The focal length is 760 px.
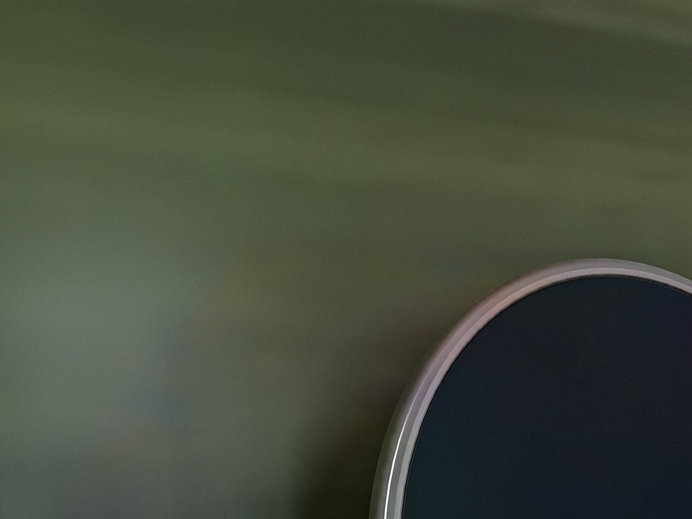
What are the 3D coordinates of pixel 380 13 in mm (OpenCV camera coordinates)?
(10, -73, 228)

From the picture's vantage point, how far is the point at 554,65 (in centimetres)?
24.3

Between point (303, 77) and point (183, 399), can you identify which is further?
point (303, 77)

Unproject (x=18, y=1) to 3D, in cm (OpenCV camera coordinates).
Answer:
(-8.3, -6.6, 19.5)

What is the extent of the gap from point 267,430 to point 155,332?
3.5cm

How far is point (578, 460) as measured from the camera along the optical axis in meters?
0.127

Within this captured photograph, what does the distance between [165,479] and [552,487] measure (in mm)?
87

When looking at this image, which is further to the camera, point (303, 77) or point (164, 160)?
point (303, 77)

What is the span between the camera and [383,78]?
221 mm

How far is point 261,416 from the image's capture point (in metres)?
0.180

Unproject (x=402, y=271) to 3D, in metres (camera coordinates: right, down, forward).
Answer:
(0.015, 0.003, 0.203)

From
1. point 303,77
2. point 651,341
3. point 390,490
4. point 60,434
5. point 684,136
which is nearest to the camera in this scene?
point 390,490

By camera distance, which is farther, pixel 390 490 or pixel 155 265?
pixel 155 265

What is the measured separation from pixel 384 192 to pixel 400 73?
0.128 ft

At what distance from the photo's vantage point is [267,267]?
0.192m

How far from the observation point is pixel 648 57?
0.842 ft

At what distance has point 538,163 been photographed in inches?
8.99

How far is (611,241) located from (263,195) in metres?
0.105

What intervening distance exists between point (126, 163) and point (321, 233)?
5.2 cm

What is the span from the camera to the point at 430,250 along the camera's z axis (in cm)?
20.8

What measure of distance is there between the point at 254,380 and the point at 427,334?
4.7 cm

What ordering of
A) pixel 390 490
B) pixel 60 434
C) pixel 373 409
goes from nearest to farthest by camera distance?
pixel 390 490 < pixel 60 434 < pixel 373 409

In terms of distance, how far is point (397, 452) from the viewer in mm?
115
